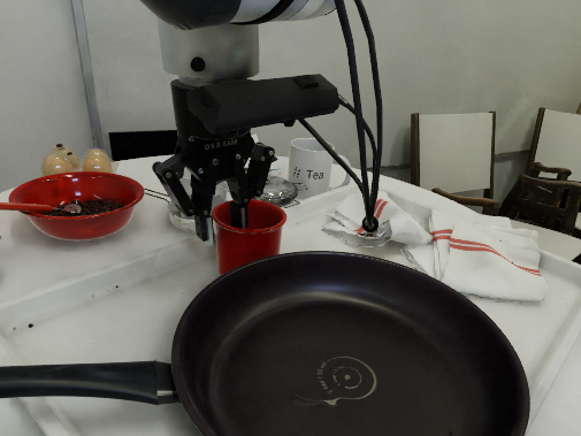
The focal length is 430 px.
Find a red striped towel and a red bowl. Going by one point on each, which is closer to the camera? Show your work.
Red striped towel: pixel (490, 268), depth ≈ 60.0 cm
Red bowl: pixel (115, 191), depth ≈ 66.1 cm
Comparison: 60.0 < 66.1
Answer: red striped towel
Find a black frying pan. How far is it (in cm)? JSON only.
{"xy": [341, 352], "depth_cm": 44.7}
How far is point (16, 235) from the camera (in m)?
0.583
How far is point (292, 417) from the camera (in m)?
0.371
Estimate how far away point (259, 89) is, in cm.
35.3
